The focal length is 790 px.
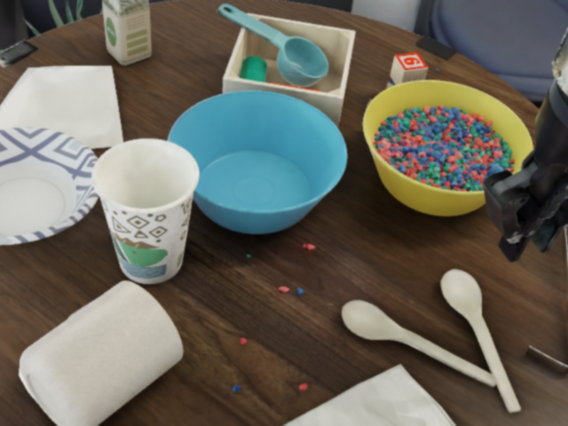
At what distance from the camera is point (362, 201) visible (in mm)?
822

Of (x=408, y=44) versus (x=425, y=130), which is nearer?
(x=425, y=130)

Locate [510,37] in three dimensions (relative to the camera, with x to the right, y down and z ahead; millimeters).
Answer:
(616, -476, 2132)

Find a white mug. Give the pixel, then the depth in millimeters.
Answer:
(80, 352), 579 millimeters

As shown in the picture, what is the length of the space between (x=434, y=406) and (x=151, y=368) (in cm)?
23.3

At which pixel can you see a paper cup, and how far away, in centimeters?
(136, 180), 71.6 centimeters

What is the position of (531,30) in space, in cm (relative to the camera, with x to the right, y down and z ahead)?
(68.0, -50.2, 215.8)

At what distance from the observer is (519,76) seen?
2.04m

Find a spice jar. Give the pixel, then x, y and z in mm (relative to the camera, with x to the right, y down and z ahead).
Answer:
[130, 20], at (-177, -220, 904)

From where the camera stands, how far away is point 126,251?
69.0cm

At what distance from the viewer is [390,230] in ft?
2.62

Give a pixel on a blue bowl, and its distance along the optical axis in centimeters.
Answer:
[237,158], 84.4 centimeters

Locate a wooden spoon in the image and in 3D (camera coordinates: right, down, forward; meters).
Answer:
[466,295], at (0.173, 0.079, 0.743)

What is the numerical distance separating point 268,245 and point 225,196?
74mm

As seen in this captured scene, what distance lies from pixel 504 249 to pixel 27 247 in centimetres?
43.5

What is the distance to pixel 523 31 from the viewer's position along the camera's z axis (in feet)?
7.07

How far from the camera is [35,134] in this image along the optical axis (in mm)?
800

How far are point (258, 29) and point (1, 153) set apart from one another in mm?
319

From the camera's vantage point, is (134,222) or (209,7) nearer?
(134,222)

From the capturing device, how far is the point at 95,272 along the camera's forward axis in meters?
0.73

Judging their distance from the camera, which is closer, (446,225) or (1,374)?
(1,374)

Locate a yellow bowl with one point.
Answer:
(520, 138)

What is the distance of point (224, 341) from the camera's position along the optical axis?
0.69 meters
